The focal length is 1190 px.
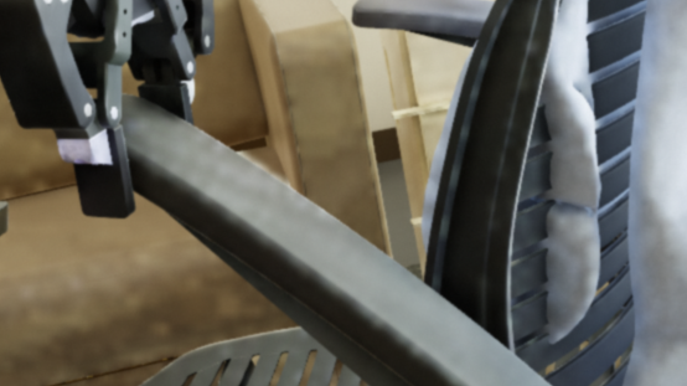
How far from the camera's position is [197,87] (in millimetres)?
1935

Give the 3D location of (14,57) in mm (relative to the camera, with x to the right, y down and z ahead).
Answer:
(-118, -48, 427)

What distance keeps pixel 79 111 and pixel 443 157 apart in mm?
205

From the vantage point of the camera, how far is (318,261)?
474 mm

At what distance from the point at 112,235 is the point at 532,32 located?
1.16 meters

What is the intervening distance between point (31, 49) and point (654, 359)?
1.121ft

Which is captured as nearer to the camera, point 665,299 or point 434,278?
point 434,278

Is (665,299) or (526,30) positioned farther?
(665,299)

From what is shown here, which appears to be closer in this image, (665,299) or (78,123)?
(78,123)

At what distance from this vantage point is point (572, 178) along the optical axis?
1.810ft

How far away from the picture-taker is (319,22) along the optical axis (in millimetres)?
1455

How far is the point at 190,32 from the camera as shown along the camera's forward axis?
52.8 centimetres

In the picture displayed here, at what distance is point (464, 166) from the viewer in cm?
51.2

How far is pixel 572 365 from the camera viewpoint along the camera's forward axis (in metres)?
0.62

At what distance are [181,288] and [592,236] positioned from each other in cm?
98.5

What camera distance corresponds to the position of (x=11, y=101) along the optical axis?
0.44 metres

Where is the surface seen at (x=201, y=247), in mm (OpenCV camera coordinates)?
(-179, 69, 1502)
